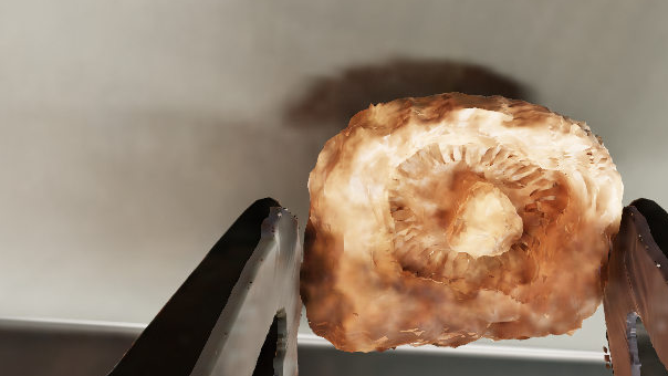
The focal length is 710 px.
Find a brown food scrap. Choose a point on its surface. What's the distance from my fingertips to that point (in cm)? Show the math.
Where the fingertips would meet: pixel (454, 229), depth ≈ 9.9 cm
Brown food scrap: pixel (505, 178), depth ≈ 10.0 cm
Ahead = object depth - fingertip depth = 10.0 - 9.9 = 0.1 cm
Right of the fingertips ≈ 0.7 cm
Down from the fingertips ≈ -0.7 cm
Straight-line distance = √(ahead² + right² + down²) = √(0.1² + 0.7² + (-0.7)²) = 1.0 cm
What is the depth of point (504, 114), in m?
0.09
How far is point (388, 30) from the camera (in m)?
0.10
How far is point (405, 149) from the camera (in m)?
0.09
